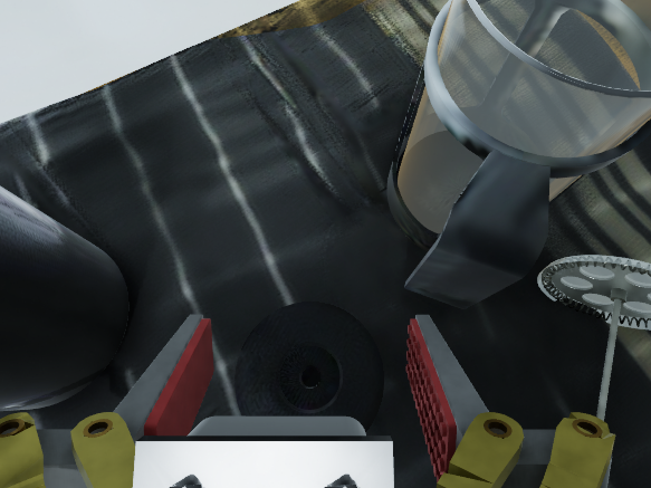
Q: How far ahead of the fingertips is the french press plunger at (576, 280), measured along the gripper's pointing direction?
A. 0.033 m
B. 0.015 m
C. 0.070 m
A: A.
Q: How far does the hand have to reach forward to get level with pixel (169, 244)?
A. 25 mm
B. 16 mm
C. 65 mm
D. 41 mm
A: C.
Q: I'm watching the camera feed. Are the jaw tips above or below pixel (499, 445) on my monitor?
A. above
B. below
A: A.
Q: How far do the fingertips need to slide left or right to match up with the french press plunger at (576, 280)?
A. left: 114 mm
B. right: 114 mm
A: B.
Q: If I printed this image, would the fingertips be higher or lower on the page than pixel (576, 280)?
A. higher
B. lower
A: B.
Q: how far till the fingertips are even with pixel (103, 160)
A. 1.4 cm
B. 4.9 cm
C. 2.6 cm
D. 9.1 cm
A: D.
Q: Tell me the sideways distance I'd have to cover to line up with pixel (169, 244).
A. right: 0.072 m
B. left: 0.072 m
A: B.
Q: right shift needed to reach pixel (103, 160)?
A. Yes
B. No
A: B.
